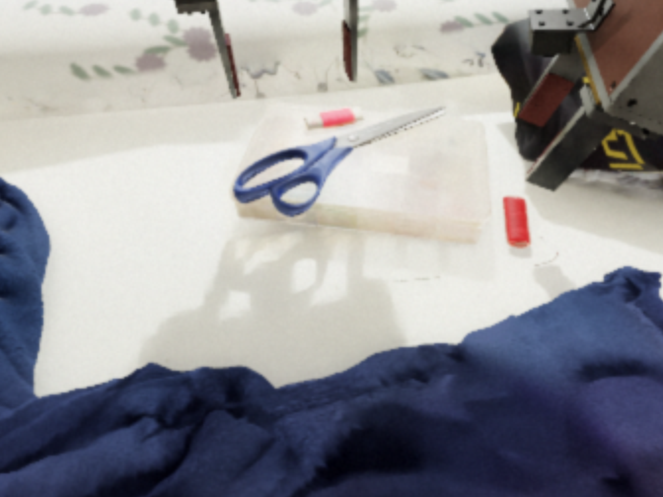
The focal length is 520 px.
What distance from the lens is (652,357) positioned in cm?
33.4

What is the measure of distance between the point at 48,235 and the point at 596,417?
15.78 inches

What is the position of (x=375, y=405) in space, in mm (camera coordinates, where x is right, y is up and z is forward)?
(30, -87, 326)

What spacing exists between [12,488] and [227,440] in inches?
4.10

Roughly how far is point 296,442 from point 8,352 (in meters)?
0.187

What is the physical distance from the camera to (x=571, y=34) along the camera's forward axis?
0.902 feet

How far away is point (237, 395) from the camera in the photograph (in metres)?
0.336

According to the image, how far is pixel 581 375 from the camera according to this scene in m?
0.335

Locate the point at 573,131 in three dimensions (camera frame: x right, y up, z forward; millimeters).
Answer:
(148, 73, 294)

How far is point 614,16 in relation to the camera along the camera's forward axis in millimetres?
254

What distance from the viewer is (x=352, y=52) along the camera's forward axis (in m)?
0.382

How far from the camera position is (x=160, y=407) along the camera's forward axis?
0.330 metres

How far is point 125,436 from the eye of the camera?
314 mm

